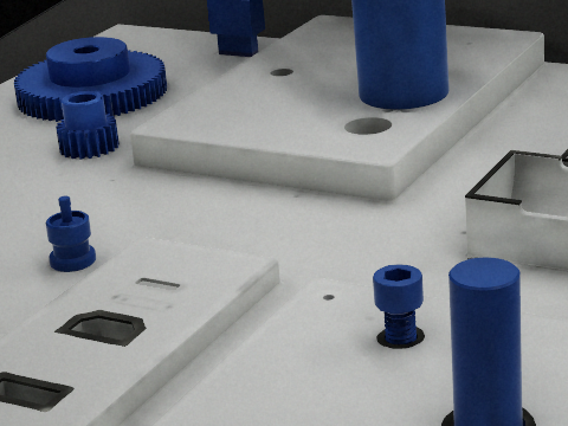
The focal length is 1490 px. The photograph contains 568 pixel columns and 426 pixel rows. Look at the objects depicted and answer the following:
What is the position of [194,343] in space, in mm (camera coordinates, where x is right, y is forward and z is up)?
(-24, 408, -36)

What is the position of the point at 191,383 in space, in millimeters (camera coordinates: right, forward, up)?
(-25, 399, -46)

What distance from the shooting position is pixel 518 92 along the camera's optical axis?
1.918 feet

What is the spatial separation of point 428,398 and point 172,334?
0.079 metres

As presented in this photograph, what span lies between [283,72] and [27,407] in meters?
0.248

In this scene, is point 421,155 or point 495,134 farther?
point 495,134

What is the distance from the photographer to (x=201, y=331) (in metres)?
0.410

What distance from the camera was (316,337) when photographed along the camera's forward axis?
39.8 centimetres

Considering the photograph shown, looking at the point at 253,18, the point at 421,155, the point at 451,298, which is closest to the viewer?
the point at 451,298

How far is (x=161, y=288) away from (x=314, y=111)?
0.131 meters

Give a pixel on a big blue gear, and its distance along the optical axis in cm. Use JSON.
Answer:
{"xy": [43, 92], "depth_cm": 60.2}

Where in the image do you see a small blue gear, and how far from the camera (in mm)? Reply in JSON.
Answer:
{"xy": [89, 127], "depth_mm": 556}

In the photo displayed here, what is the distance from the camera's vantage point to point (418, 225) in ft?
1.572

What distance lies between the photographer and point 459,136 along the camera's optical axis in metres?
0.540

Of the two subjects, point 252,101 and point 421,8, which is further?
point 252,101

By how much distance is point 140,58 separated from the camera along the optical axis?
634mm

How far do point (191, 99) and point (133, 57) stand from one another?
0.078 metres

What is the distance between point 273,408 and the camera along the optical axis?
14.45 inches

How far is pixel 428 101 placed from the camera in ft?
1.764
